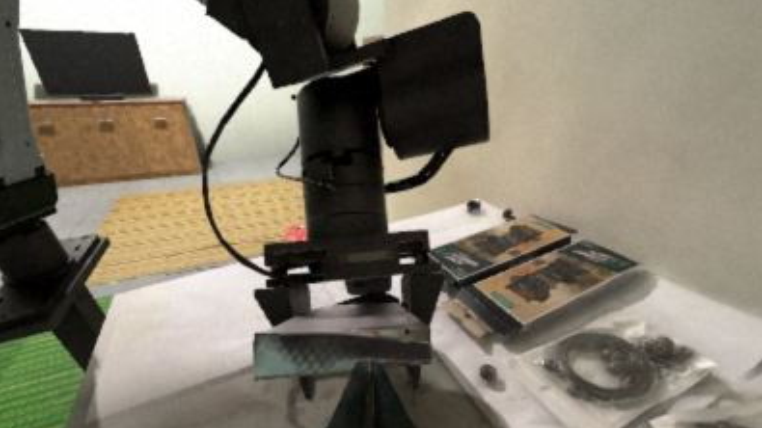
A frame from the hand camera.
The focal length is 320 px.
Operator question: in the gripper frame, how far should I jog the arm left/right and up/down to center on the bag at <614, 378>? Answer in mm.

The gripper should go 194 mm right and 114 mm down.

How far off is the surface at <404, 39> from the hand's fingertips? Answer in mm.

179 mm from the fingertips.

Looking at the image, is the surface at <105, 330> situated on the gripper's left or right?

Pretty sure it's left.

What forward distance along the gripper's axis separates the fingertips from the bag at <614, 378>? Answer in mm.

Around 108 mm forward.

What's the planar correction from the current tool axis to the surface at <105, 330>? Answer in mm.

The alignment correction needed for the surface at <105, 330> in the gripper's frame is 276 mm left and 144 mm down.

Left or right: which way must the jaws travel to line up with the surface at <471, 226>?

It's right for the surface at <471, 226>.

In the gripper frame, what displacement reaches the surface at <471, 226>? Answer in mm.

Measured from the fingertips in the gripper's frame, the surface at <471, 226> lies 175 mm right, 91 mm down and 396 mm forward.

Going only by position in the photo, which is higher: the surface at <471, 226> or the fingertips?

The surface at <471, 226> is higher in the photo.

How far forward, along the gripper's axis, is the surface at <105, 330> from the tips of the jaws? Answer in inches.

8.7 in.

